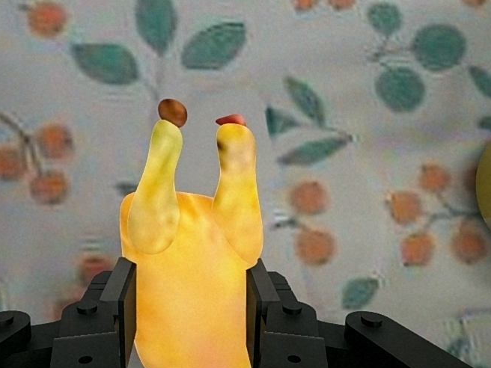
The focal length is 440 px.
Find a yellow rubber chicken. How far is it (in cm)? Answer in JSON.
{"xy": [178, 304], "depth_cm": 13.6}
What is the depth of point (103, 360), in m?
0.080
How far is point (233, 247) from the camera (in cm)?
14.1
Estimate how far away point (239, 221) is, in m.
0.141
